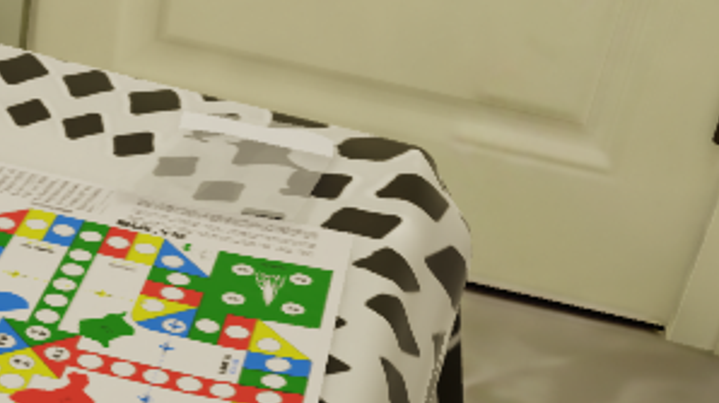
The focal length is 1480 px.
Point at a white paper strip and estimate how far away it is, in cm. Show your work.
Pixel: (324, 145)
Opposite edges: (181, 117), (332, 146)
Span in pixels = √((332 − 181)² + (146 − 117)²) = 154 px
Physical span ≈ 8.3 cm
Distance from the camera = focal length × physical span / span in pixels = 1480 × 8.3 / 154 = 79.8 cm
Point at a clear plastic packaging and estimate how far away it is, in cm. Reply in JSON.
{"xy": [196, 167], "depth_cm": 76.4}
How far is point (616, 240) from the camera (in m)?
1.70
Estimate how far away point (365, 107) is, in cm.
168.7
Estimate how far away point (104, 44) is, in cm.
170.6
